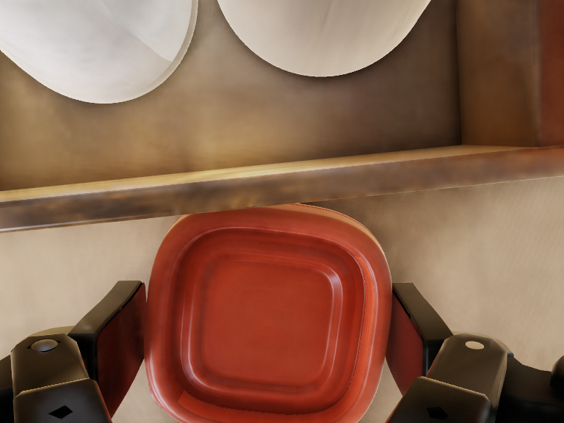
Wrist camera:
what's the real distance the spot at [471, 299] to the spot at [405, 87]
Around 3.0 inches.
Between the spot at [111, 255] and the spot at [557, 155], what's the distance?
Around 5.1 inches.
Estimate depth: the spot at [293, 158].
Around 5.9 inches.
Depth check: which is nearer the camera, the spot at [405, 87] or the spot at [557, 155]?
The spot at [557, 155].
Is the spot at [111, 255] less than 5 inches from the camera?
No.
